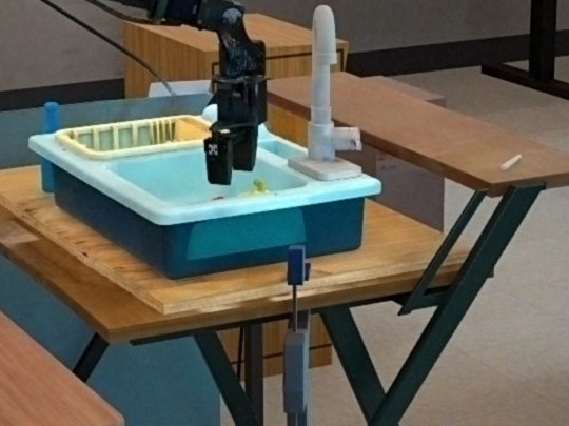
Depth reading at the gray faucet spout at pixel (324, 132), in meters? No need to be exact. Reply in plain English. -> Looks like 2.0m.
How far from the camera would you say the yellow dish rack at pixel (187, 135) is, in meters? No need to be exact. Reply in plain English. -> The camera is 2.2m from the yellow dish rack at pixel (187, 135).
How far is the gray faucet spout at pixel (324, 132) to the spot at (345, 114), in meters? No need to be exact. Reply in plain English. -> They're about 0.3m apart.
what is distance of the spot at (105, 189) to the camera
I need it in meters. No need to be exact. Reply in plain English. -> Roughly 1.9m.
